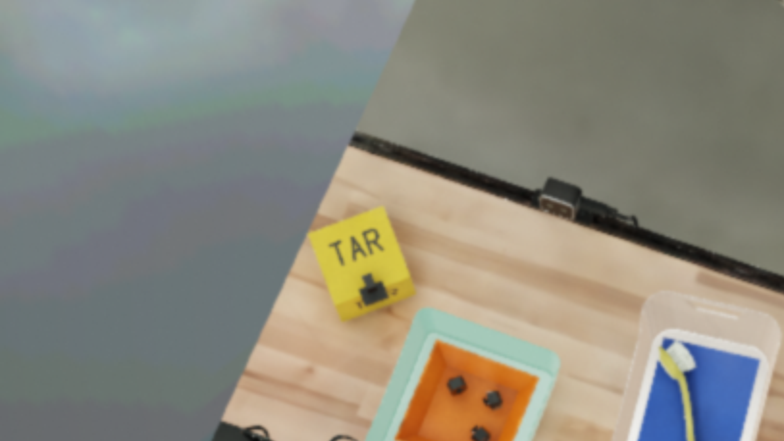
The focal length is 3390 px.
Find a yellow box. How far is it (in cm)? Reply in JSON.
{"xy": [380, 274], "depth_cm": 403.0}
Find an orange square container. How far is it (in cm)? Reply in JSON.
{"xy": [432, 420], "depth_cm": 405.0}
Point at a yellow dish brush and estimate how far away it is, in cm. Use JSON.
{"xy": [675, 366], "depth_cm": 403.1}
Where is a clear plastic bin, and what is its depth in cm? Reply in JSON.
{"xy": [667, 314], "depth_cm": 404.6}
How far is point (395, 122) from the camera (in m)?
5.047
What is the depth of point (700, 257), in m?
4.118
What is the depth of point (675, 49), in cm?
507.7
